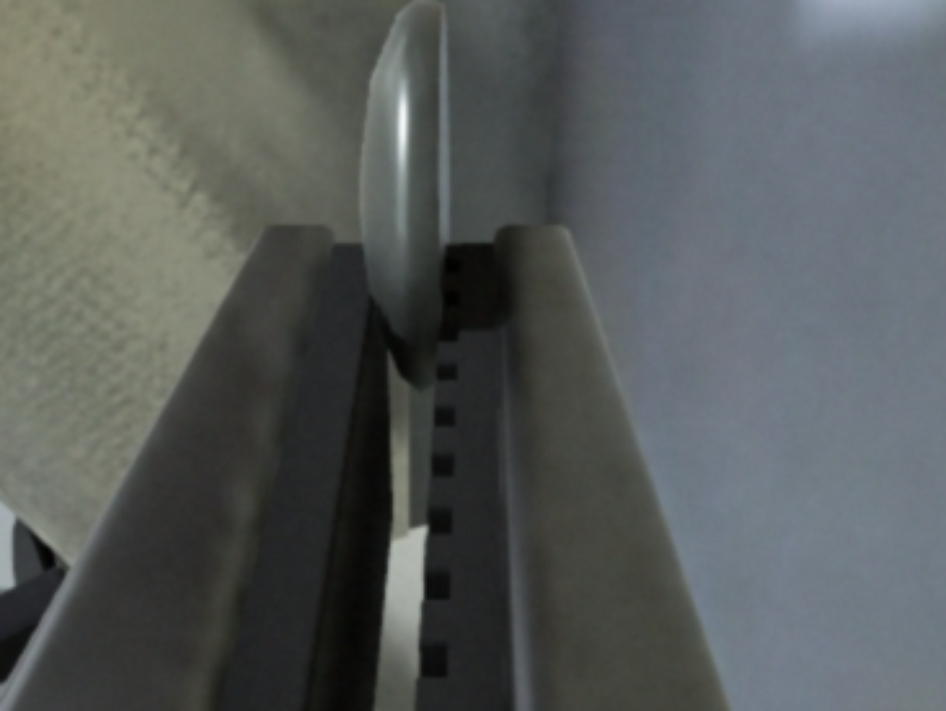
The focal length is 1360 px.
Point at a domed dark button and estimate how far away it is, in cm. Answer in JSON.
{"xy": [417, 81], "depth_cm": 6.9}
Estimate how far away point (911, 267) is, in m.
0.149
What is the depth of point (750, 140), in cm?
16.8
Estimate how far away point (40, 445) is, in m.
0.178
